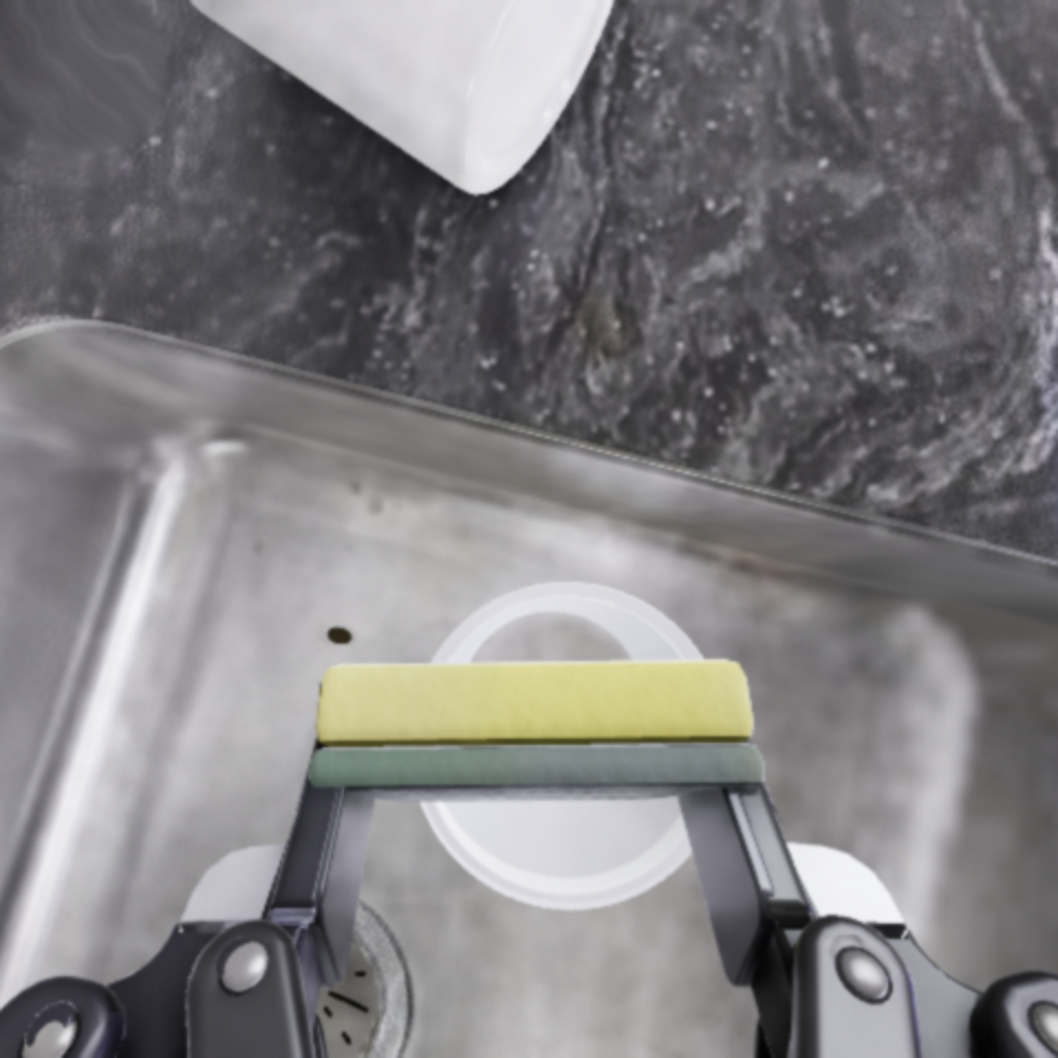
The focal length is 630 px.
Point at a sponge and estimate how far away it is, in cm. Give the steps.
Position in the image: (627, 728)
Edges: (317, 734), (753, 728)
Size in the image = √((753 − 317)² + (734 − 728)²) = 436 px
Actual size ≈ 6.7 cm
Distance = focal length × actual size / size in the image = 630 × 6.7 / 436 = 9.7 cm
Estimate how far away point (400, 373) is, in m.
0.176
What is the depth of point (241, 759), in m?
0.304
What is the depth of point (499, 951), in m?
0.298
